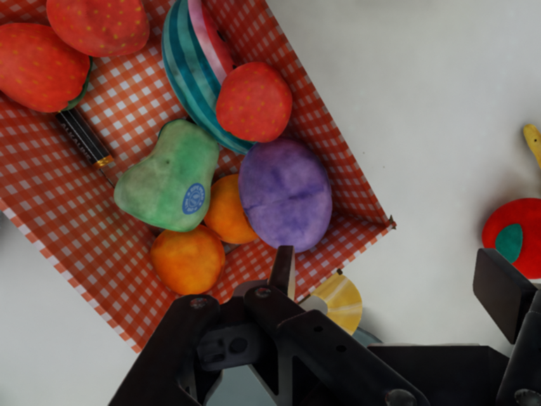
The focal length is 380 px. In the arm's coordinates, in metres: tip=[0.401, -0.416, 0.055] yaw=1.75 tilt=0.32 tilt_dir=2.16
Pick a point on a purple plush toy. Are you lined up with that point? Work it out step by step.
Purple plush toy: pixel (267, 183)
Where the gripper would land: (321, 216)
Gap right in the picture ≈ -0.036 m
Gap up in the picture ≈ 0.023 m
Picture right, in the arm's axes = (cos(yaw), sin(yaw)) = (cos(1.75), sin(1.75)) = (-0.178, 0.984)
Picture up, in the arm's axes = (-sin(yaw), cos(yaw)) = (-0.984, -0.178)
Move = gap right · picture right + gap up · picture up = -0.036 · (-0.178, 0.984) + 0.023 · (-0.984, -0.178) = (-0.016, -0.040) m
Target = tip + move = (0.401, -0.416) + (-0.016, -0.040) = (0.385, -0.456) m
Distance to move = √((-0.016)² + (-0.040)²) = 0.043 m
Lined up (within 0.02 m)? 0.043 ≥ 0.02, so no
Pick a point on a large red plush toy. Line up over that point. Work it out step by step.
Large red plush toy: pixel (527, 229)
Where the gripper would land: (321, 216)
Gap right in the picture ≈ 0.210 m
Gap up in the picture ≈ -0.029 m
Picture right, in the arm's axes = (cos(yaw), sin(yaw)) = (cos(1.75), sin(1.75)) = (-0.178, 0.984)
Picture up, in the arm's axes = (-sin(yaw), cos(yaw)) = (-0.984, -0.178)
Move = gap right · picture right + gap up · picture up = 0.210 · (-0.178, 0.984) + (-0.029) · (-0.984, -0.178) = (-0.009, 0.212) m
Target = tip + move = (0.401, -0.416) + (-0.009, 0.212) = (0.392, -0.204) m
Distance to move = √((-0.009)² + 0.212²) = 0.212 m
Lined up before the move (within 0.02 m)? 0.212 ≥ 0.02, so no
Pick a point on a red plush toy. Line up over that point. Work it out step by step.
Red plush toy: pixel (259, 91)
Where the gripper would land: (321, 216)
Gap right in the picture ≈ -0.041 m
Gap up in the picture ≈ 0.081 m
Picture right, in the arm's axes = (cos(yaw), sin(yaw)) = (cos(1.75), sin(1.75)) = (-0.178, 0.984)
Picture up, in the arm's axes = (-sin(yaw), cos(yaw)) = (-0.984, -0.178)
Move = gap right · picture right + gap up · picture up = -0.041 · (-0.178, 0.984) + 0.081 · (-0.984, -0.178) = (-0.072, -0.055) m
Target = tip + move = (0.401, -0.416) + (-0.072, -0.055) = (0.329, -0.471) m
Distance to move = √((-0.072)² + (-0.055)²) = 0.091 m
Lined up before the move (within 0.02 m)? 0.091 ≥ 0.02, so no
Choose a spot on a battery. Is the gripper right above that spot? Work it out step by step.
Battery: pixel (70, 125)
Where the gripper would land: (321, 216)
Gap right in the picture ≈ -0.163 m
Gap up in the picture ≈ 0.059 m
Picture right, in the arm's axes = (cos(yaw), sin(yaw)) = (cos(1.75), sin(1.75)) = (-0.178, 0.984)
Picture up, in the arm's axes = (-sin(yaw), cos(yaw)) = (-0.984, -0.178)
Move = gap right · picture right + gap up · picture up = -0.163 · (-0.178, 0.984) + 0.059 · (-0.984, -0.178) = (-0.029, -0.171) m
Target = tip + move = (0.401, -0.416) + (-0.029, -0.171) = (0.372, -0.587) m
Distance to move = √((-0.029)² + (-0.171)²) = 0.173 m
Lined up (within 0.02 m)? 0.173 ≥ 0.02, so no
